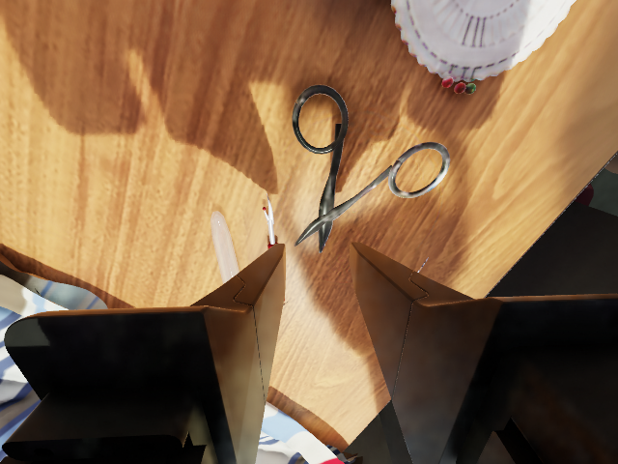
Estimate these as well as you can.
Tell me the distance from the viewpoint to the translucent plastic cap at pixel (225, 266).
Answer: 13.8 centimetres
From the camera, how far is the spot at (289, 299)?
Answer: 16.2 centimetres
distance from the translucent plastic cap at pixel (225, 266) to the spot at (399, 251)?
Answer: 9.9 centimetres
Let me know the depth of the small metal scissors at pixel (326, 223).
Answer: 13.8 centimetres
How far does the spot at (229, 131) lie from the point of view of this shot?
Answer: 11.7 centimetres
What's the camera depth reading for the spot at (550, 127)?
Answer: 12.3 centimetres
